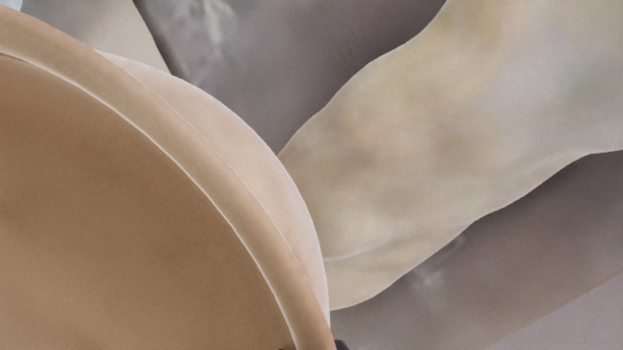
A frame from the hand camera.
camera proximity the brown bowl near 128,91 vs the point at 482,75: the brown bowl near 128,91
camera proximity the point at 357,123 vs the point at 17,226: the point at 17,226
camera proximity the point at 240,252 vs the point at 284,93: the point at 240,252
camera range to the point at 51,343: 5 inches
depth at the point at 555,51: 5 inches
